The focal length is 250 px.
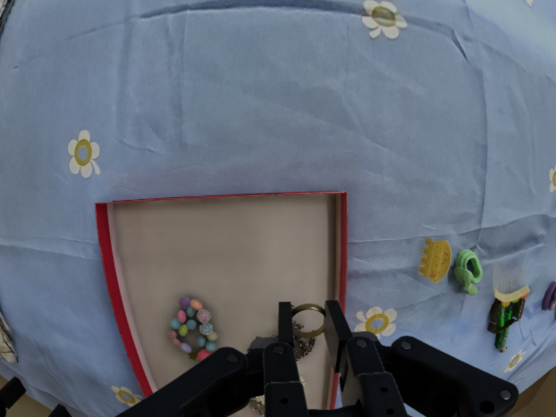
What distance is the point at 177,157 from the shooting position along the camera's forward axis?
7.85 inches

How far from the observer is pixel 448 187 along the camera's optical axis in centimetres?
20.5

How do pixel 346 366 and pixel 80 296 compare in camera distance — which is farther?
pixel 80 296

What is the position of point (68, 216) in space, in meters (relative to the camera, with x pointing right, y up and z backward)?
(-0.224, -0.009, -0.205)

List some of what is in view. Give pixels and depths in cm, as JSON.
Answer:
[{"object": "colourful beaded bracelet", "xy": [206, 330], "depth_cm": 20.6}, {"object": "green bow hair tie", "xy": [467, 275], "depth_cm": 19.6}]

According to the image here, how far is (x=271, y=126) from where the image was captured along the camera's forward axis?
0.643 feet

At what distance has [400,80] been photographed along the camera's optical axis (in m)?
0.188

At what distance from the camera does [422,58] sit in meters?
0.184

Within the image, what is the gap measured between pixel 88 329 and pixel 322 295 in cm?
27.1

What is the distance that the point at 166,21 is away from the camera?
0.176 m

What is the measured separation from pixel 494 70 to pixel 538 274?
29.7 centimetres

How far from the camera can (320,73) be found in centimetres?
18.7

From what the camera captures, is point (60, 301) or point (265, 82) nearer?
point (265, 82)

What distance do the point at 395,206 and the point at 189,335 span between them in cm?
23.2

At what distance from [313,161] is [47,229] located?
0.992 ft

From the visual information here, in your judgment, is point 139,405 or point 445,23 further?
point 445,23

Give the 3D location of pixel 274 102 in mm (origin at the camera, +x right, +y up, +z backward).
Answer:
(-3, 86, -192)

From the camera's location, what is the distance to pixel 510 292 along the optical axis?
0.710ft
